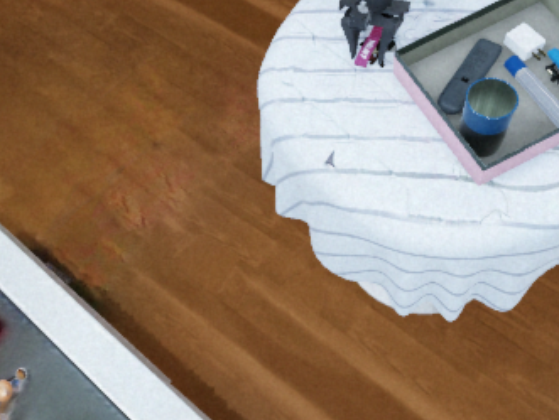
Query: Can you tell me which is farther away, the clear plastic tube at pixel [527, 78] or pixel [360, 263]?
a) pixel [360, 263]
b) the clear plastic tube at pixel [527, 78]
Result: a
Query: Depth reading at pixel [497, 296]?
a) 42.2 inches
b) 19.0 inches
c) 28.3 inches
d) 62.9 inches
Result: a
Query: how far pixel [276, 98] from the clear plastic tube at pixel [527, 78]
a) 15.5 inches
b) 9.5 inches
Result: a
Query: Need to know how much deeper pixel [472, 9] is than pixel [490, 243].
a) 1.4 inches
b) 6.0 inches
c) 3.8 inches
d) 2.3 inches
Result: b
